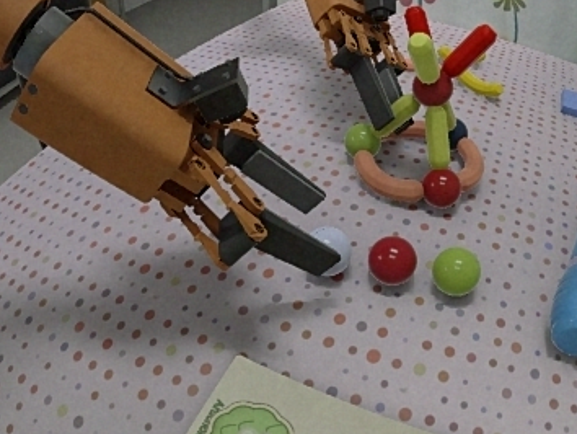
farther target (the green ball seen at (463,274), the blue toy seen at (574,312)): The green ball.
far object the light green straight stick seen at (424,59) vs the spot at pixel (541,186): The spot at pixel (541,186).
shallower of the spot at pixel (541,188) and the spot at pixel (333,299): The spot at pixel (333,299).
